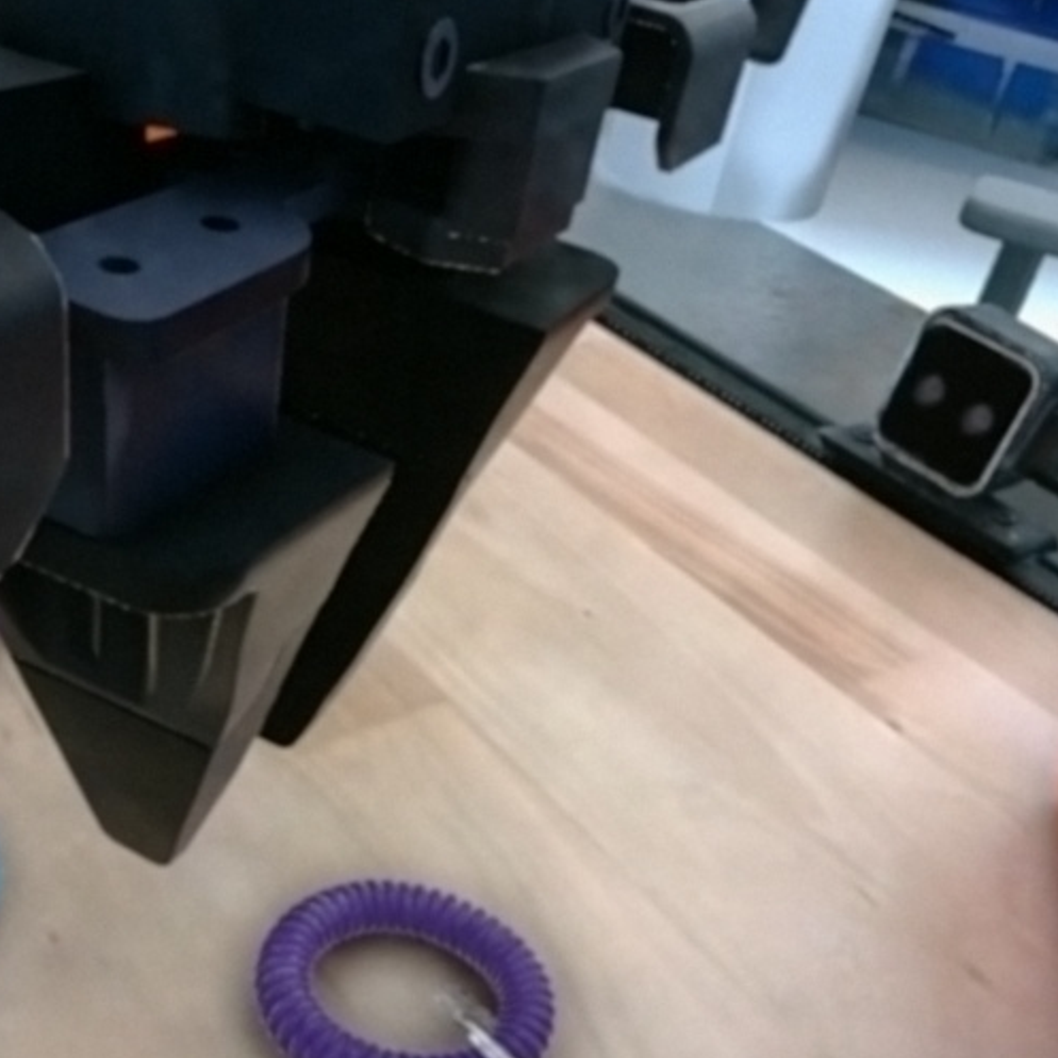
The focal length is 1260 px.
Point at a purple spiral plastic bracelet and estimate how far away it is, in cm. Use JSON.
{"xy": [282, 1001], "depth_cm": 20.4}
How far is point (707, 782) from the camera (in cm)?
27.9
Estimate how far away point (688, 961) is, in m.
0.238
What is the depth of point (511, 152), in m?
0.101
